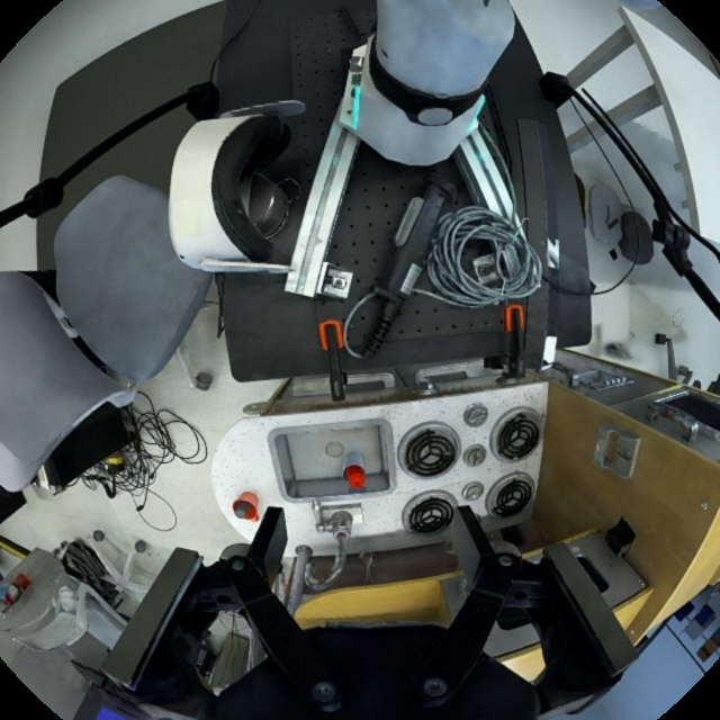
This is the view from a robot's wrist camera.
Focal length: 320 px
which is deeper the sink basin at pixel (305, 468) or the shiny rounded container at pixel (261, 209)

Looks like the sink basin.

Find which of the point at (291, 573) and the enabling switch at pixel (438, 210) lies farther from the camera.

The point at (291, 573) sits farther back.

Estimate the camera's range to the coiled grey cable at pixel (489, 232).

0.371m or so.

